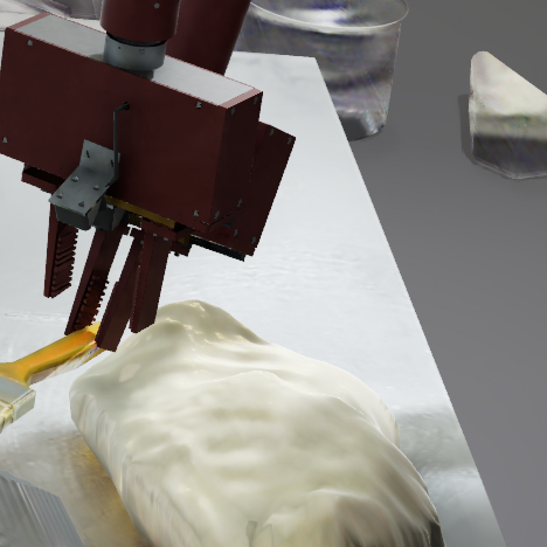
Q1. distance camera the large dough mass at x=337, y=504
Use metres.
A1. 2.22

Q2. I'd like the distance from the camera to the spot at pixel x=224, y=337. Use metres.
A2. 2.44

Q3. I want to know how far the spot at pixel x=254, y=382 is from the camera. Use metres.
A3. 2.33

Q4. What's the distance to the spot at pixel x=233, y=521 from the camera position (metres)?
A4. 2.26

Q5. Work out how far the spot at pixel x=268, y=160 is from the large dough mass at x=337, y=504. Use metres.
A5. 0.24

